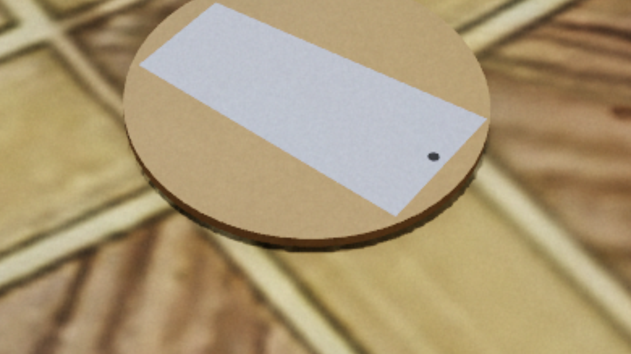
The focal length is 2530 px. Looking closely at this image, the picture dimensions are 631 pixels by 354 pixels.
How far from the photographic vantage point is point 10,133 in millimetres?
366

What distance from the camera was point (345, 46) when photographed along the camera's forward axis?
0.377 m

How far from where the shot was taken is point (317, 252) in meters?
0.353

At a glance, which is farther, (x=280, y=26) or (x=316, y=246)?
(x=280, y=26)

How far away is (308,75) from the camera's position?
1.221 feet

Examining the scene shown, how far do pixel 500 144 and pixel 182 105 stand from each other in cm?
4.7

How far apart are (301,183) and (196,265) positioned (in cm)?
2.0

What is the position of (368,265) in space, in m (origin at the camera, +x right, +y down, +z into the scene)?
(0.007, 0.012, 0.352)

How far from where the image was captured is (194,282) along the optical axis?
0.349 m

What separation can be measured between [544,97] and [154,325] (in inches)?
2.81

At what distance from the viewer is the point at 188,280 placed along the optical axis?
0.349 meters

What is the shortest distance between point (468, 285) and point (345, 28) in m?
0.050

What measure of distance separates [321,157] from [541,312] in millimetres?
40

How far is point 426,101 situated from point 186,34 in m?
0.038

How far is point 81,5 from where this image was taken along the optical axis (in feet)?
1.262

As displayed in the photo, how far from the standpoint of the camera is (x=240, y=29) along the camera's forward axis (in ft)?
1.241

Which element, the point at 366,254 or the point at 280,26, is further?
the point at 280,26

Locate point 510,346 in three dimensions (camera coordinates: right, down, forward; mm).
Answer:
(26, 23, 343)

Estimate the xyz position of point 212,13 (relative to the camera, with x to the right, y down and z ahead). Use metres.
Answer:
(-0.015, -0.025, 0.380)

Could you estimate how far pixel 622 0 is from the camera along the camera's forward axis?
389 mm
